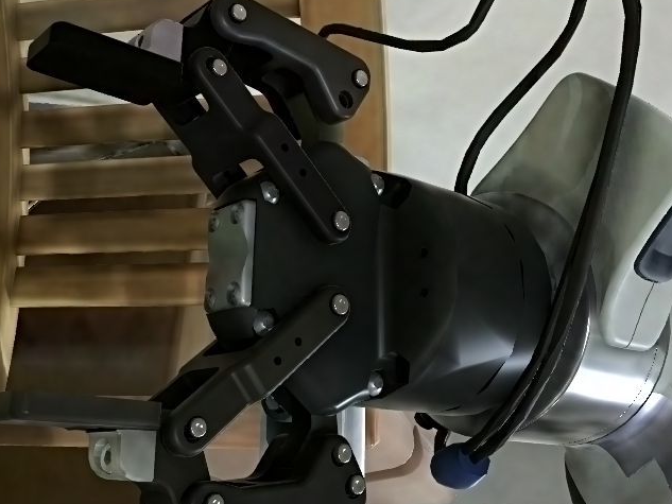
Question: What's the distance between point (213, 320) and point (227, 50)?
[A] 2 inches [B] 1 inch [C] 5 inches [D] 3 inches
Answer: D

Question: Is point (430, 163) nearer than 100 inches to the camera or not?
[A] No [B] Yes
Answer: B

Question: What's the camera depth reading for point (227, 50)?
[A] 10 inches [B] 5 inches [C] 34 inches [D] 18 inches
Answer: A

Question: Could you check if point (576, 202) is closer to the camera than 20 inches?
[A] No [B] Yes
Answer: B

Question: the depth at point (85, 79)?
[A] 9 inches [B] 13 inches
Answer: A

